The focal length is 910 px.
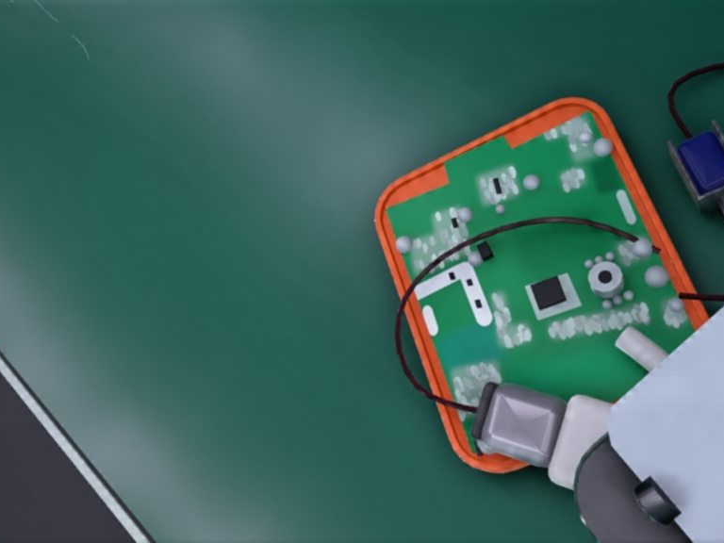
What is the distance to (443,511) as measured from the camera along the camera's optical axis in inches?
8.46

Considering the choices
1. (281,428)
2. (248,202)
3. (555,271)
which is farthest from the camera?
(248,202)

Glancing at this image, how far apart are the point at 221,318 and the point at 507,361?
3.40 inches

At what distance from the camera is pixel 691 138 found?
0.206m

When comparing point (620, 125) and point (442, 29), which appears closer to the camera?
point (620, 125)

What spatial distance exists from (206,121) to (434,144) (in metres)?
0.076

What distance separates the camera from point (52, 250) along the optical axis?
11.32 inches

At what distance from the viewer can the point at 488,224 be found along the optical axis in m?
0.220

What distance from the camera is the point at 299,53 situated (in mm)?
269

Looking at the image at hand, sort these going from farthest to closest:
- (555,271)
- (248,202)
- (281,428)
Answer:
(248,202), (281,428), (555,271)

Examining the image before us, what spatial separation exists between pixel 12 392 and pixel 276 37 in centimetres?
13.7

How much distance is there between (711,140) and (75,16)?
216 millimetres

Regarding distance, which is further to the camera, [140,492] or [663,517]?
[140,492]

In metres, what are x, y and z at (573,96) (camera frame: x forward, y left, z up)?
(0.230, -0.053, 0.044)

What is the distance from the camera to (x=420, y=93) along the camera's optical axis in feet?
0.815

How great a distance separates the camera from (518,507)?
208mm

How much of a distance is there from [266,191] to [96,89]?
82 mm

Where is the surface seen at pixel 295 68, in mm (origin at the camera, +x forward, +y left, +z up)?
(268, 20, 60)

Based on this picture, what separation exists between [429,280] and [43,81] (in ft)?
0.553

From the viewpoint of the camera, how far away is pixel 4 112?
0.315m

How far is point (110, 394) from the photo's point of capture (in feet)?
0.862

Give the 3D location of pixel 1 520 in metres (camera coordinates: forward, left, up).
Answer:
(0.269, 0.108, -0.075)

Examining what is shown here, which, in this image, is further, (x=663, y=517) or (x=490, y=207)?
(x=490, y=207)
